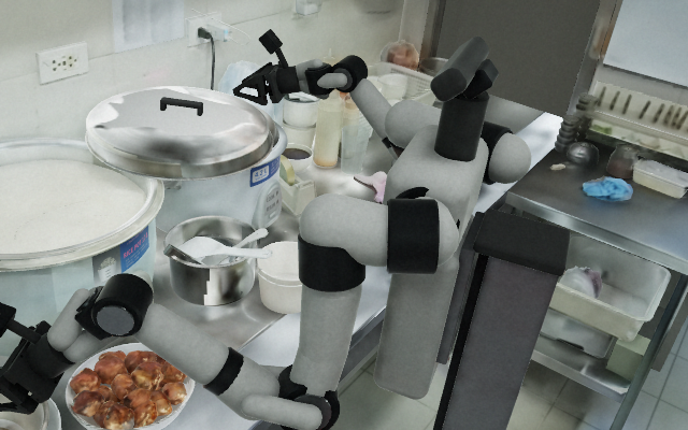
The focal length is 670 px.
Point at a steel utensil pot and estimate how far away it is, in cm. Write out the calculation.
Position in the image: (185, 285)
Endpoints: (170, 280), (253, 282)
Size in the image = √((253 − 170)² + (282 − 280)²) = 83 px
True size ≈ 17.5 cm
Distance from the camera = focal length × true size ÷ size in the image = 670 × 17.5 ÷ 83 = 141.3 cm
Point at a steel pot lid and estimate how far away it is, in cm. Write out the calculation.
Position in the image: (176, 146)
Endpoints: (86, 133), (271, 133)
Size in the image = 271 − 86 = 185 px
True size ≈ 38.1 cm
Distance from the camera = focal length × true size ÷ size in the image = 670 × 38.1 ÷ 185 = 138.0 cm
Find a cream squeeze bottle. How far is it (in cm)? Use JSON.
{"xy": [328, 106], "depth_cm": 190.6}
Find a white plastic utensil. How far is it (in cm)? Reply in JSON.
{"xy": [192, 247], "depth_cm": 144.3}
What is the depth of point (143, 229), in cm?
123.7
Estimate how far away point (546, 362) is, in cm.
217.6
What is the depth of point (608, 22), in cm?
221.0
